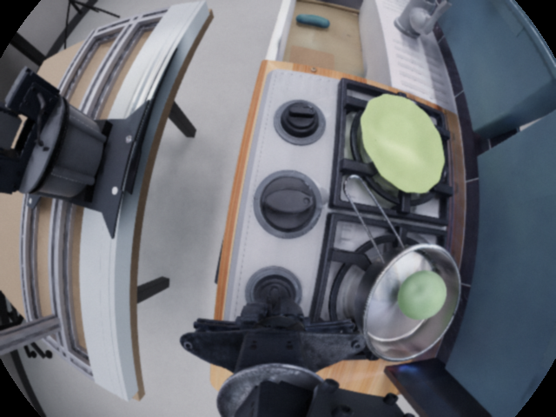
In the comparison between the teal capsule at (321, 22) and the yellow green plate at (397, 119), the closer to the camera is the yellow green plate.
Measured from the camera, the green pear at (422, 289) is 12.5cm away.
Looking through the camera, the knob at (287, 194) is about 16.4cm away.
From the camera's viewpoint, the farther of pixel (53, 140) and pixel (114, 122) is pixel (114, 122).
